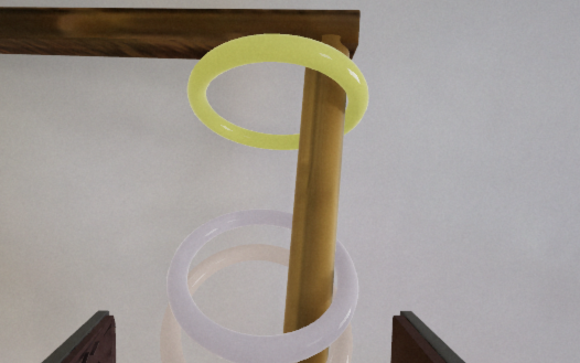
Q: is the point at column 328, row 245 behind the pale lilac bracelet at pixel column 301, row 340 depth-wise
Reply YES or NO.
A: YES.
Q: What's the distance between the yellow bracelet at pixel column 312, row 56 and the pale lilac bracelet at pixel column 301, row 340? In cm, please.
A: ~8.2 cm
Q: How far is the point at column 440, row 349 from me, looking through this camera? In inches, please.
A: Roughly 3.0 in from the viewpoint.
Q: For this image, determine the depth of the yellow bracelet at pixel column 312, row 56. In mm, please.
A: Roughly 81 mm from the viewpoint.
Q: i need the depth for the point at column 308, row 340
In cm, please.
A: 8.0 cm from the camera.
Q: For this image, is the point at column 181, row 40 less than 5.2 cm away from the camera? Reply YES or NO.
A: NO.
